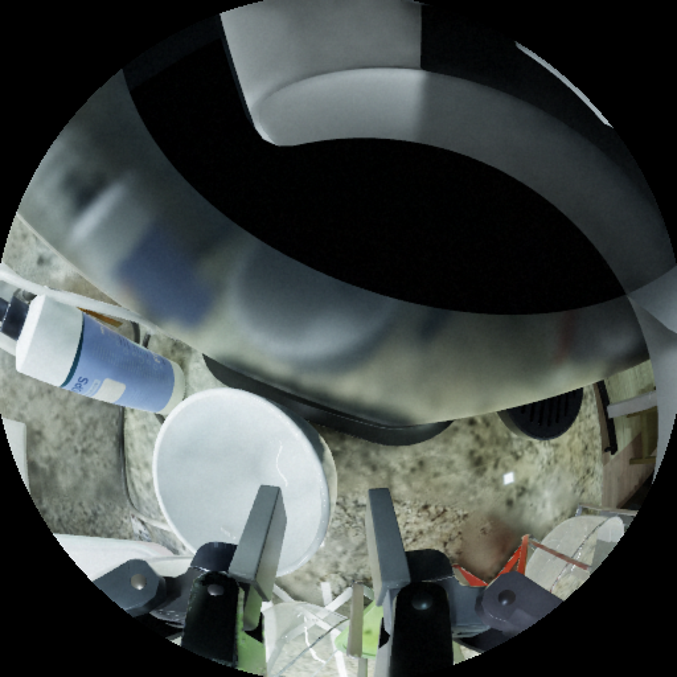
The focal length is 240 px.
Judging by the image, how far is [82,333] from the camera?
3.76 inches

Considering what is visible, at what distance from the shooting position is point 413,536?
148mm

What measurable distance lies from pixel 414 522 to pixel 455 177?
244 mm

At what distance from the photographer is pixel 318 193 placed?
0.13 m

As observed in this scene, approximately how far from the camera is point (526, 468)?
0.15 meters

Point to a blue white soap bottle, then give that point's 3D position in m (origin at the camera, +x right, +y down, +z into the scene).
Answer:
(154,388), at (-0.167, 0.045, 0.168)

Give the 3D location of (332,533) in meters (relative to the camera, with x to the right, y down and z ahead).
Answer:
(-0.005, 0.166, 0.156)

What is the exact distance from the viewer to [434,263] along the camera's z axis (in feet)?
0.49

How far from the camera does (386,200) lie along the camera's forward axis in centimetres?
11.8

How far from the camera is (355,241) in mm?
159

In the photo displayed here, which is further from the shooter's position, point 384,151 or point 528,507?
point 528,507

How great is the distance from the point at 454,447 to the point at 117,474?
37.9 centimetres

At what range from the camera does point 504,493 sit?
0.15 meters

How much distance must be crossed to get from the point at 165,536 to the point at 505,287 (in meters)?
0.39

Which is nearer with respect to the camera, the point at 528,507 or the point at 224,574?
the point at 224,574

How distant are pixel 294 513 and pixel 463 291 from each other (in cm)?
19.8

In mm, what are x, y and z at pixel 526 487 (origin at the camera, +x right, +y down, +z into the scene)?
(182, 144, 147)

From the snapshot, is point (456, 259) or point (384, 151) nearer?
point (384, 151)
